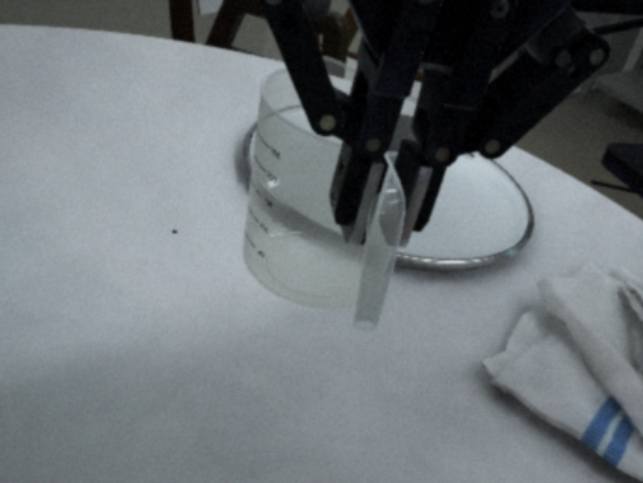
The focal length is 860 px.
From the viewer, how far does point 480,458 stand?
477mm

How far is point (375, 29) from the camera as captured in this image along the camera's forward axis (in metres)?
0.278

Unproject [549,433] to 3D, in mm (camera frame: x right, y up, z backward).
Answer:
(137, -115, -507)

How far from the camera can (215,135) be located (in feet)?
2.368

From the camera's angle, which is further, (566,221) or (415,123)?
(566,221)

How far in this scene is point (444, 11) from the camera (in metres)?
0.278

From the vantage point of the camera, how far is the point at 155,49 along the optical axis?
2.750 feet

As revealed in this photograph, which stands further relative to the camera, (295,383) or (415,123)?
(295,383)

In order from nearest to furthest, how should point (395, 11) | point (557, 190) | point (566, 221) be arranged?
point (395, 11) → point (566, 221) → point (557, 190)

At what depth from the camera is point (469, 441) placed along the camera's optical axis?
48.6 cm

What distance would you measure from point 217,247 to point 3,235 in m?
0.132

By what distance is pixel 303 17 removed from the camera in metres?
0.271

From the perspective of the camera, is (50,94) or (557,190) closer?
(50,94)

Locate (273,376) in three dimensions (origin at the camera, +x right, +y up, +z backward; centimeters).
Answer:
(-2.8, -7.7, -49.5)

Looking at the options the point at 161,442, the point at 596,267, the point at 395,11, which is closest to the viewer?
the point at 395,11

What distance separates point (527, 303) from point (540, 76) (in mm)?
343

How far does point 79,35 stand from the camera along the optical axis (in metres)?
0.822

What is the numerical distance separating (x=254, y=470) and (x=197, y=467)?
1.12 inches

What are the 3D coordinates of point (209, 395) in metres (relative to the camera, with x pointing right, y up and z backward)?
(-0.060, -0.084, -0.471)

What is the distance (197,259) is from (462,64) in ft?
1.057

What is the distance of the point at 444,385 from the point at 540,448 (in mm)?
69

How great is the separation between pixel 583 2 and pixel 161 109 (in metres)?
0.433

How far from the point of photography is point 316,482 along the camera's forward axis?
17.20 inches
